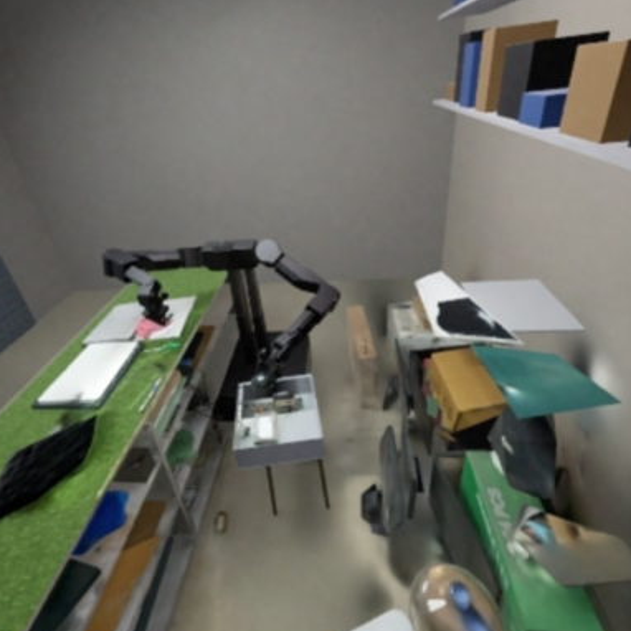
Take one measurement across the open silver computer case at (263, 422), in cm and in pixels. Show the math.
True span ≈ 34.6 cm
Endpoints: (234, 426), (318, 415)
Span in pixels = sqrt((318 - 234)^2 + (426 - 415)^2) = 85 px
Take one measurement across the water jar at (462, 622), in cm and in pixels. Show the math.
True span ≈ 24.6 cm
Endpoints: (411, 622), (501, 622)
Span in pixels = 501 - 411 = 90 px
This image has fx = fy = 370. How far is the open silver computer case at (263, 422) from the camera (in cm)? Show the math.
Depth = focal length * true span / span in pixels = 370 * 34.6 / 85 = 150.6 cm
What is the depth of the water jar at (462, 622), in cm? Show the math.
Depth = focal length * true span / span in pixels = 370 * 24.6 / 90 = 101.1 cm
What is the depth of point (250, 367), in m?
2.279
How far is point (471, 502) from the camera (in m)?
1.417
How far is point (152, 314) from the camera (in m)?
1.602
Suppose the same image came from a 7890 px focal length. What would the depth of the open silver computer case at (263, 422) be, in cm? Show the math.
Depth = focal length * true span / span in pixels = 7890 * 34.6 / 85 = 3211.7 cm
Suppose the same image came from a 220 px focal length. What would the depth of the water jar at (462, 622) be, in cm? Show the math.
Depth = focal length * true span / span in pixels = 220 * 24.6 / 90 = 60.1 cm
